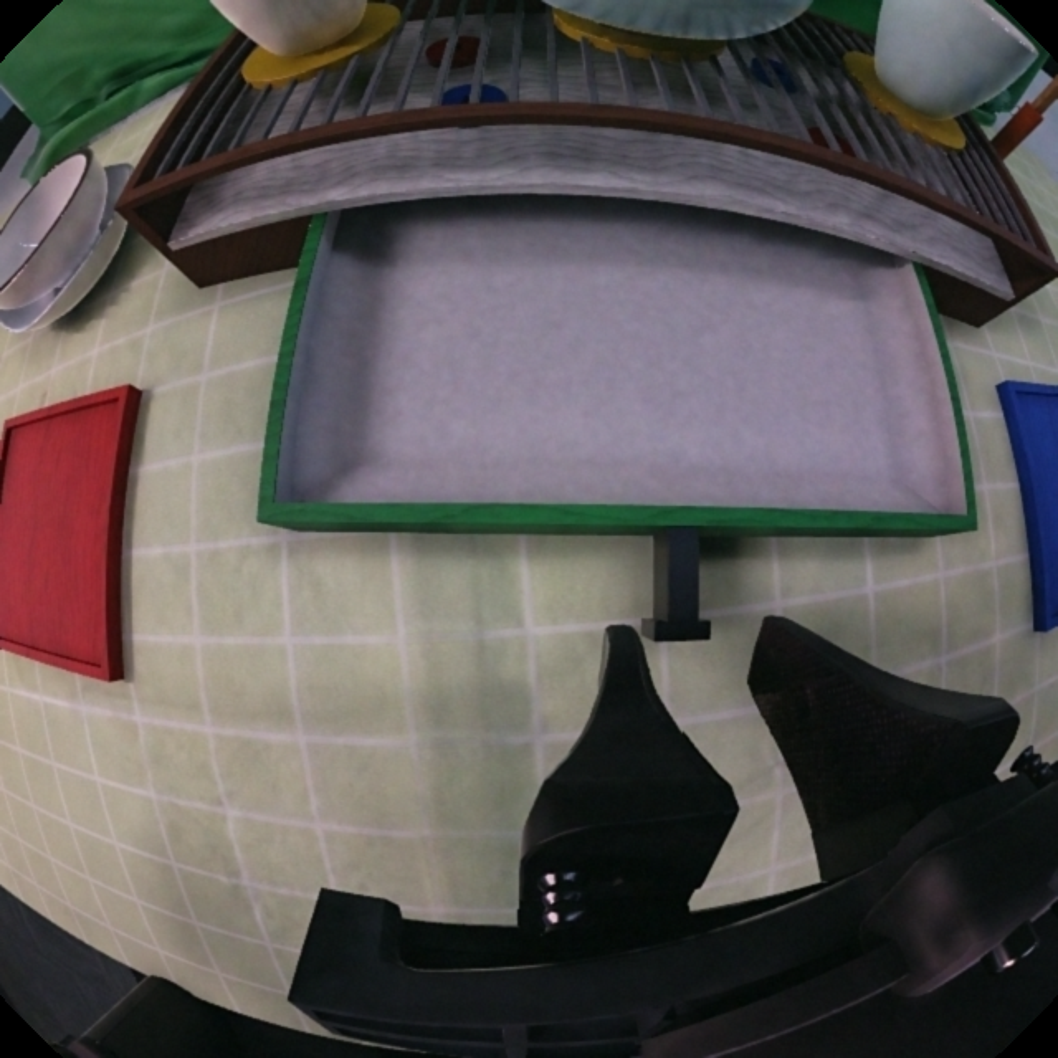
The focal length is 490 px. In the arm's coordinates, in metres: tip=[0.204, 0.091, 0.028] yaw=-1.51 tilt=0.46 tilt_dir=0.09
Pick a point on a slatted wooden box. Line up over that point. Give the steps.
Slatted wooden box: pixel (505, 313)
Going straight down, the gripper lands at: (653, 633)
Offset right in the image ≈ -0.054 m
Offset up in the image ≈ 0.118 m
Image right, in the arm's axes = (cos(yaw), sin(yaw)) = (cos(-1.51), sin(-1.51)) = (0.061, -0.998)
Image up, in the arm's axes = (-sin(yaw), cos(yaw)) = (0.998, 0.061)
Move = offset right × image right + offset up × image up = -0.054 × (0.061, -0.998) + 0.118 × (0.998, 0.061) = (0.114, 0.061) m
Goal = tip + move = (0.204, 0.091) + (0.114, 0.061) = (0.318, 0.152) m
Length of the move = √(0.114² + 0.061²) = 0.129 m
Lined up before moving (within 0.02 m)? 0.129 ≥ 0.02, so no
